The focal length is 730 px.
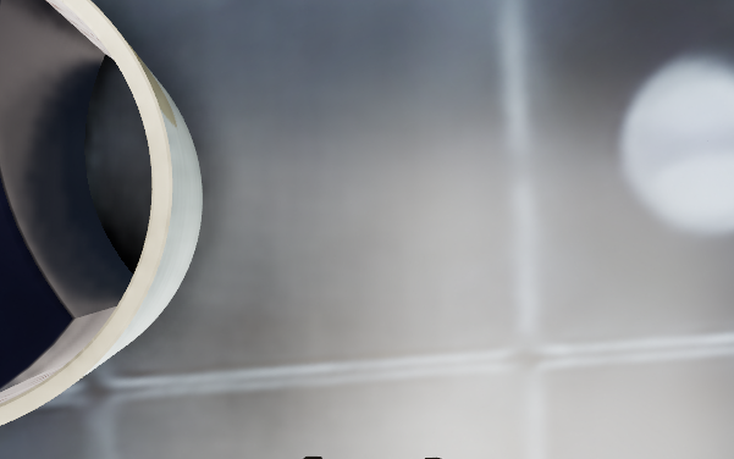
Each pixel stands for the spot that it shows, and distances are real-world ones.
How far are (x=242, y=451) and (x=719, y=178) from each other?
0.450 ft

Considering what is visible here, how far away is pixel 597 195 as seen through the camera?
181 mm

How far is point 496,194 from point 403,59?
0.040 metres

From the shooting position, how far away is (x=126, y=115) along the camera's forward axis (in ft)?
0.571

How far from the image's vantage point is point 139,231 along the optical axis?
17.4 cm

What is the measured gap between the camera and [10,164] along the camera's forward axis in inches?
4.87

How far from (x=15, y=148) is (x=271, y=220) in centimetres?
6.2

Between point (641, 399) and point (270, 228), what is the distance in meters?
0.102

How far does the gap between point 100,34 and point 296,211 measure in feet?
0.215

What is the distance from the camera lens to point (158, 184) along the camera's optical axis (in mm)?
125

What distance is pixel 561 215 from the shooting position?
181mm

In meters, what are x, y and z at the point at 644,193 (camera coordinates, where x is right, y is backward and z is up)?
(0.070, -0.182, 0.009)

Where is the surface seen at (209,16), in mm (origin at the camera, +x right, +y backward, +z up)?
(-37, -176, 51)

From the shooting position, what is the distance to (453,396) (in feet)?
0.584

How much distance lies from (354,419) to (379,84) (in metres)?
0.081

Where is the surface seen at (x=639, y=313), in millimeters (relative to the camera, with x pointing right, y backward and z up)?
(69, -182, -21)

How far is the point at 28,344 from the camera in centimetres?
11.4

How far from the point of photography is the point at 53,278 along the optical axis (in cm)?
11.8
